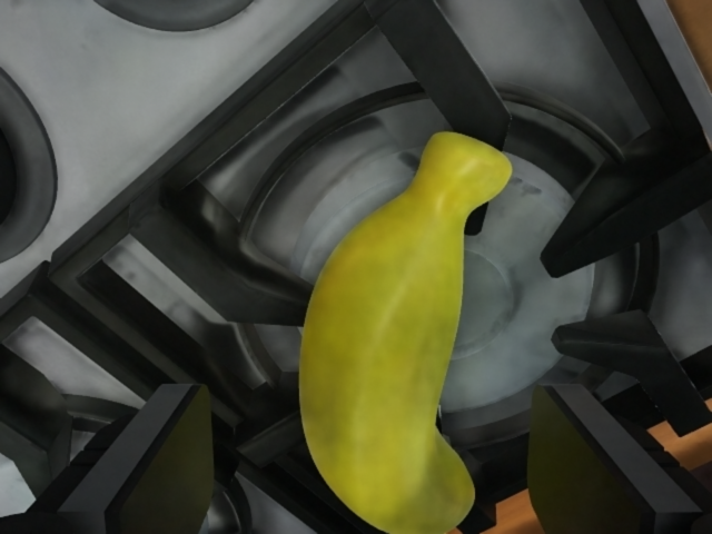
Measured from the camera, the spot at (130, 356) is 15.6 centimeters away.
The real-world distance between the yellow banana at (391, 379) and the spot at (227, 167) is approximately 6.5 centimeters.
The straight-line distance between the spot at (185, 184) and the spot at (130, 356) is 5.5 centimeters.
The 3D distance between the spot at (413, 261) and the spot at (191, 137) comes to 6.0 centimeters.
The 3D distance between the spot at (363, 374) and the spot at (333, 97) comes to 6.1 centimeters.
